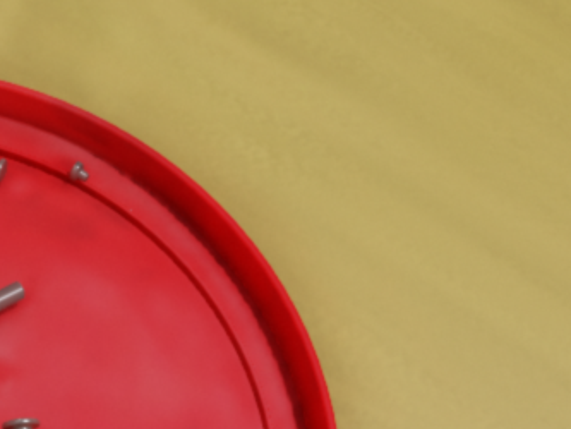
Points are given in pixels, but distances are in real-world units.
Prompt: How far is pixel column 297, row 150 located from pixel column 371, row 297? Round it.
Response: 1 inch

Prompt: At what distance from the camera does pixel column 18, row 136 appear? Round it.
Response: 12 inches

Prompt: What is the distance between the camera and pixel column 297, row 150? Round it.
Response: 12 inches

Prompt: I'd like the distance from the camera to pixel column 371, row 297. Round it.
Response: 12 inches

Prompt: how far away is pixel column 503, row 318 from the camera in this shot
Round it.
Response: 12 inches

